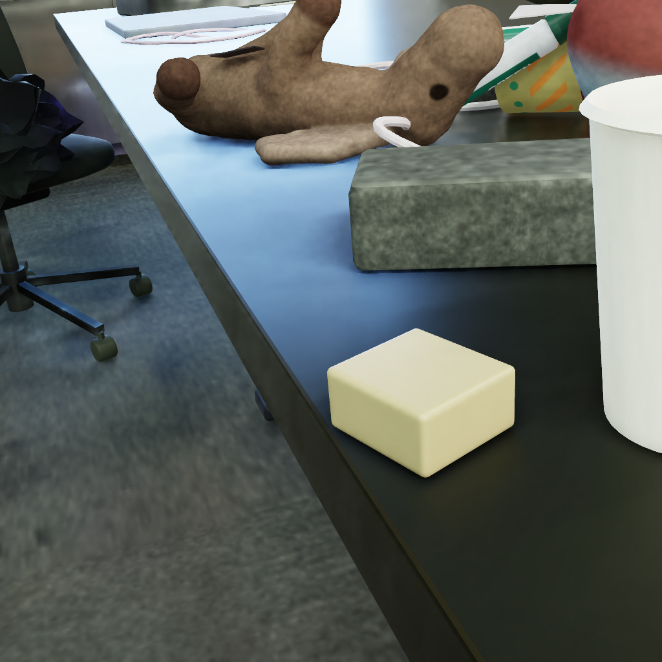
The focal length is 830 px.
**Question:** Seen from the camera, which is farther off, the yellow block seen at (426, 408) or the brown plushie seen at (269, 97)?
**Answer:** brown plushie

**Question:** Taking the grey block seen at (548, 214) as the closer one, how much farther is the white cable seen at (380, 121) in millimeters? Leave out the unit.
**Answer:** 123

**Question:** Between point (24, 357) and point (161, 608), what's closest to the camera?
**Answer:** point (161, 608)

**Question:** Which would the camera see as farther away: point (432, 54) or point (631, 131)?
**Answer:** point (432, 54)

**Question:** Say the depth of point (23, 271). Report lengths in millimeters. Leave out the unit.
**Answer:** 2005

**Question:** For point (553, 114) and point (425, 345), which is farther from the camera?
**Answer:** point (553, 114)

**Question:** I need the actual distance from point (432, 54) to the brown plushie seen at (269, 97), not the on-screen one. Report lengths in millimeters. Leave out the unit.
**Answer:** 95

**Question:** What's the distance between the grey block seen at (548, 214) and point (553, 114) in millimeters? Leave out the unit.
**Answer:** 251

